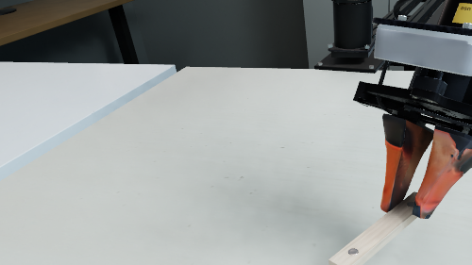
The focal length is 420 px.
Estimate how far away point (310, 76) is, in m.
0.78
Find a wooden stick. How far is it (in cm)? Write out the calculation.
Pixel: (386, 227)
Edges: (370, 226), (385, 245)
Apparent size = sqrt((385 - 370)**2 + (245 - 226)**2) = 24 px
Actual size ~ 1.9 cm
Distance = focal length * actual size / apparent size = 420 * 1.9 / 24 = 33.2 cm
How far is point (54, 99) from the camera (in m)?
0.79
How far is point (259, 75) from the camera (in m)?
0.81
